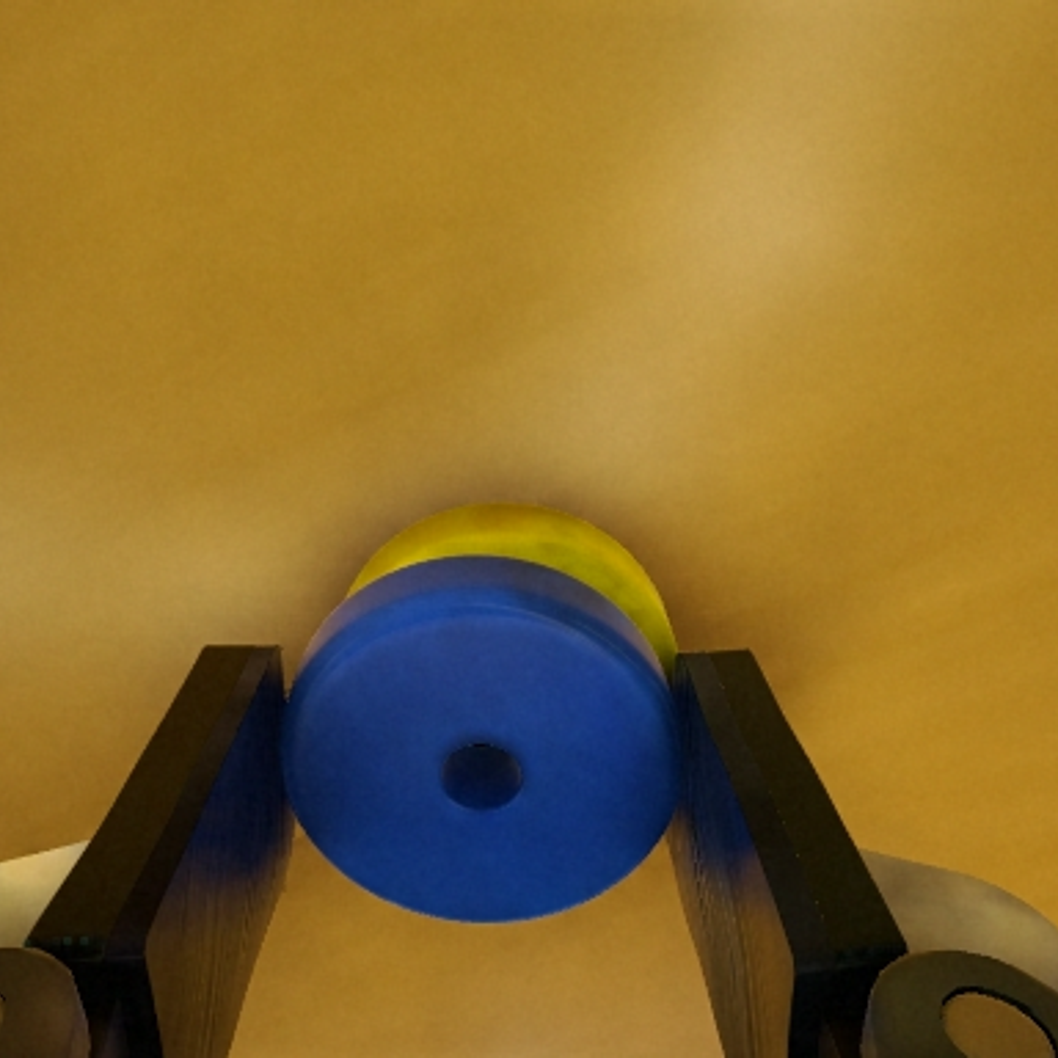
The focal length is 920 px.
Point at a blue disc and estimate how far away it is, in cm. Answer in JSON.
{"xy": [447, 665], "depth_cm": 8.2}
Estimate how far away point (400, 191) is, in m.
0.08
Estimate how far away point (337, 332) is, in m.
0.09
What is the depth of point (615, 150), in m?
0.08
